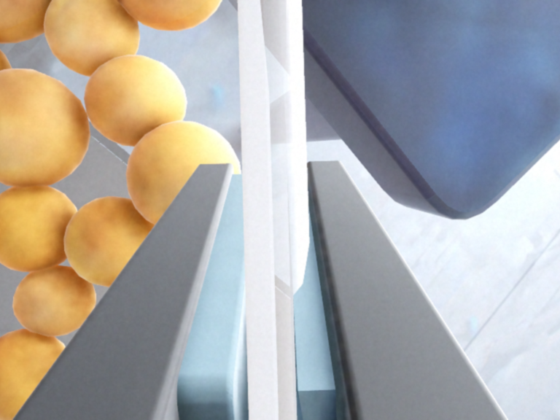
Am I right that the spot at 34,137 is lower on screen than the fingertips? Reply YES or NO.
NO
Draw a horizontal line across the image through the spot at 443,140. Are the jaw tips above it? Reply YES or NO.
NO
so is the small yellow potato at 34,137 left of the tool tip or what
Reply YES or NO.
YES
